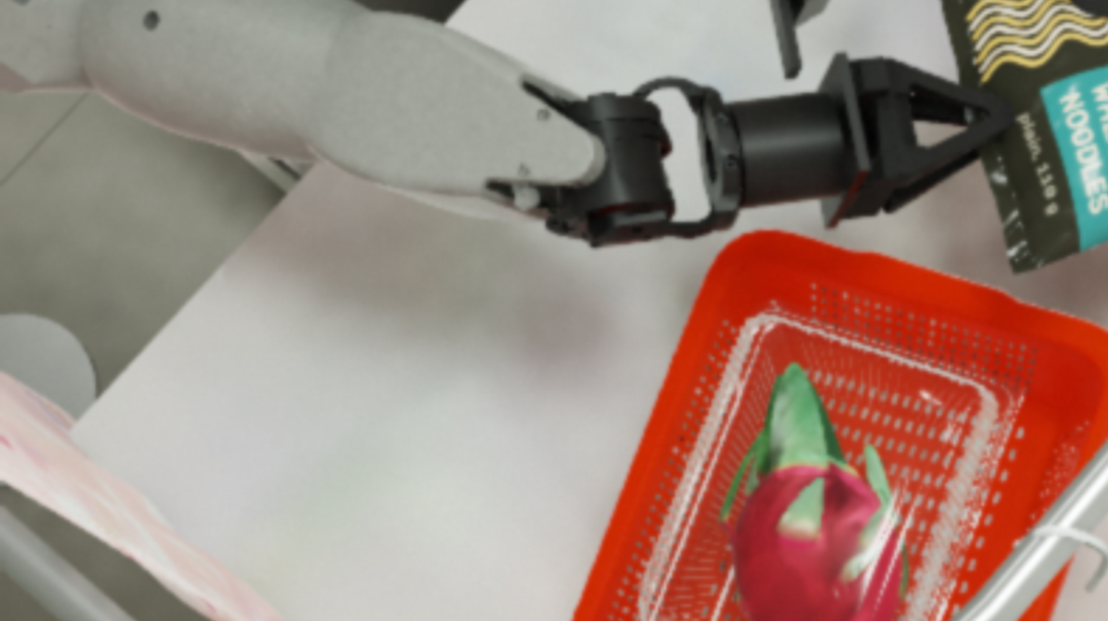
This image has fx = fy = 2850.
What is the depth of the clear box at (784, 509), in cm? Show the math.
Actual span ≈ 17.1 cm
Opposite edges: (683, 472), (959, 573)
Span in the image = √((959 - 683)² + (573 - 472)²) = 294 px
Distance from the camera = focal length · actual span / span in the image = 2850 · 17.1 / 294 = 165.8 cm
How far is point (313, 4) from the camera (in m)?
1.535
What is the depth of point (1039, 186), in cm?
152.2
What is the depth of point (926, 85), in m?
1.515
